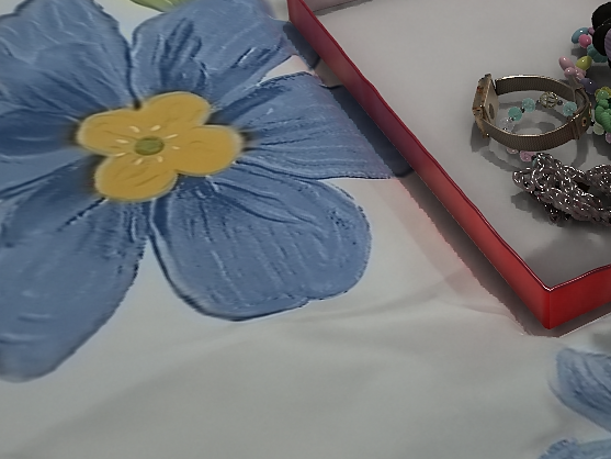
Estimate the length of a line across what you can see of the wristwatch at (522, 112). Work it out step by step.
True size ≈ 6.1 cm
Edges: (473, 112), (591, 112)
Apparent size = 591 - 473 = 118 px
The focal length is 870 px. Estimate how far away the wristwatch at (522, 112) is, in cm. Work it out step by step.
Distance = focal length * true size / apparent size = 870 * 6.1 / 118 = 45.0 cm
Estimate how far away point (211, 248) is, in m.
0.41
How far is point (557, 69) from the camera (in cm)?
51.9
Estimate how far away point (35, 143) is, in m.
0.45
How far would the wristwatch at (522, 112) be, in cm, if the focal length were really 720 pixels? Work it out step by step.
Distance = focal length * true size / apparent size = 720 * 6.1 / 118 = 37.2 cm
